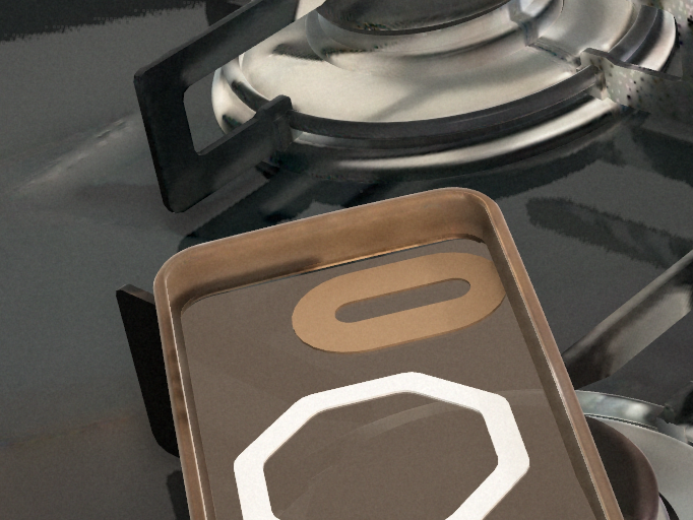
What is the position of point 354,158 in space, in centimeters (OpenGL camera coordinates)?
(0.2, 2.7, -65.0)

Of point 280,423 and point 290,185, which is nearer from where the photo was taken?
point 280,423

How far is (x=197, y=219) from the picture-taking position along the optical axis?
648 millimetres

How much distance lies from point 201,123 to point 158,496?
0.172 m

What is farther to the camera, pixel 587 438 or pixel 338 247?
pixel 338 247

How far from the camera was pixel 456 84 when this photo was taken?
65.7 centimetres

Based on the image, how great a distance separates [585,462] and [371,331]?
0.247 ft

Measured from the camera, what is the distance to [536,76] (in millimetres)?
656

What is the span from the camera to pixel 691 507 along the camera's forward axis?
19.19 inches

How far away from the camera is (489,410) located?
469 millimetres

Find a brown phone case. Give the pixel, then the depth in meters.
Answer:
(481, 460), 0.457 meters

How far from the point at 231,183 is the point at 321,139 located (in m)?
0.027

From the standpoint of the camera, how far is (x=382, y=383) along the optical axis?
48.3 centimetres

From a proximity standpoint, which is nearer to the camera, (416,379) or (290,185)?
(416,379)

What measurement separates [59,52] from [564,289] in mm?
224

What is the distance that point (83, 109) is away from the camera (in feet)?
2.339

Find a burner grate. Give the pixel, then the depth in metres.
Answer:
(170, 136), 0.632 metres

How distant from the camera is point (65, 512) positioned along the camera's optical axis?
0.549 m

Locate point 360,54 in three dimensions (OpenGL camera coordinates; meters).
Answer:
(0.004, 0.057, -0.670)
